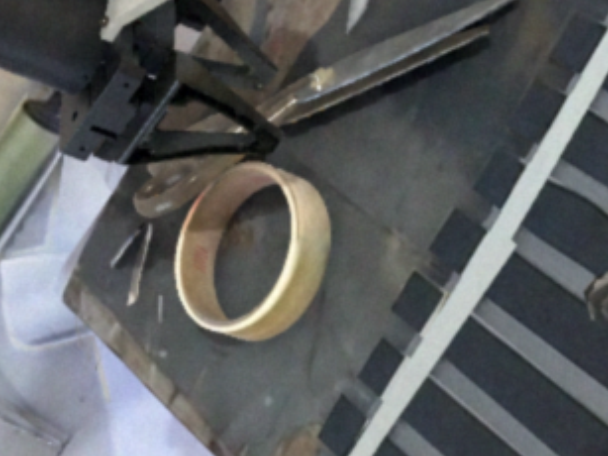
Is the separation between the spot at (420, 443) and the camera under 140 centimetres? Answer in JSON.
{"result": true}

Is the wide beige tape roll at pixel (307, 236) more distant from the camera than 200 centimetres? Answer in JSON.
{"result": false}

Depth-wise, which is further back, the spot at (107, 26) or the spot at (131, 312)? Answer in JSON.
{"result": "spot at (131, 312)"}

distance camera the shears at pixel (395, 52)
(Unit: centimeters) Answer in JSON.
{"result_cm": 88.9}

camera to the spot at (426, 447) distance pls
(Unit: centimeters) Answer in JSON.
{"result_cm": 82.5}

